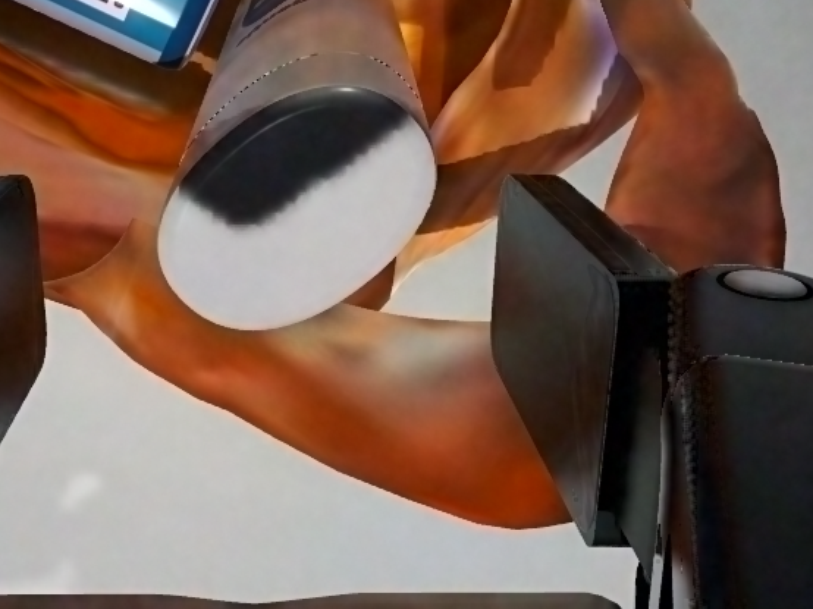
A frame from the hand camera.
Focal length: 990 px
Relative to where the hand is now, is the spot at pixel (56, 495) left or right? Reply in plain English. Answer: To reach the spot at pixel (56, 495), the hand has to go left.
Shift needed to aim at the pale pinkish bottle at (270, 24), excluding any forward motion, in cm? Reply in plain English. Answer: Lining the jaws up with the pale pinkish bottle at (270, 24) requires a translation of 0.0 centimeters to the right and 2.1 centimeters up.
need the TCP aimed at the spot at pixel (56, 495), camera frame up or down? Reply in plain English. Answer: Aiming the end effector at the spot at pixel (56, 495) requires, in the camera image, a move down.
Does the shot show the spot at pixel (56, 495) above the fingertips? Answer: No.
